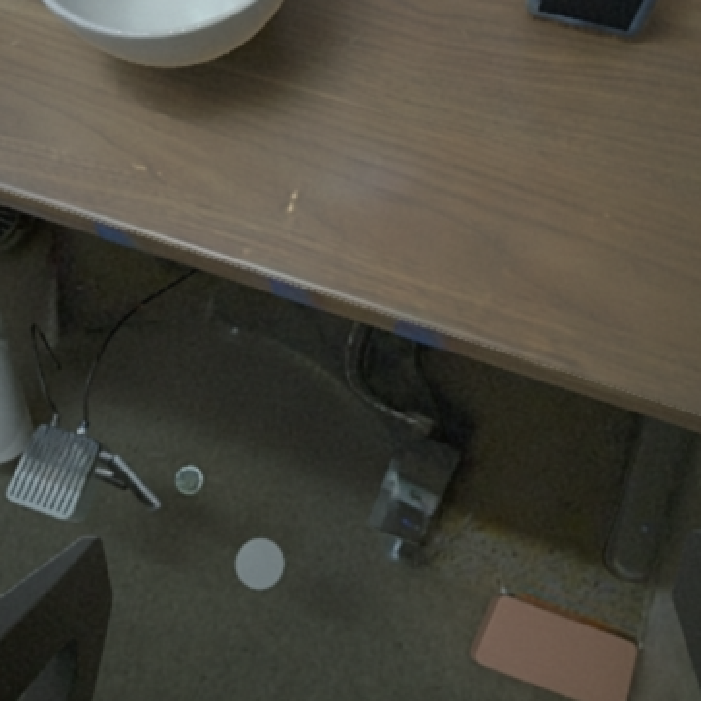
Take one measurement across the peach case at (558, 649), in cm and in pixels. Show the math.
Physical size ~ 10.0 cm
Endpoints: (544, 688), (569, 620)
Size in the image = sqrt((569 - 544)**2 + (688 - 620)**2) = 72 px
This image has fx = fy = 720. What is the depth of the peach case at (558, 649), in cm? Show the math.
Distance = focal length * physical size / size in the image = 720 * 10.0 / 72 = 100.0 cm
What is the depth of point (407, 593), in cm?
111.1
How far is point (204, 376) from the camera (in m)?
1.25
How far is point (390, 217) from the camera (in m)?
0.36
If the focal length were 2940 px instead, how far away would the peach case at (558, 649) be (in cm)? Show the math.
Distance = focal length * physical size / size in the image = 2940 * 10.0 / 72 = 408.3 cm
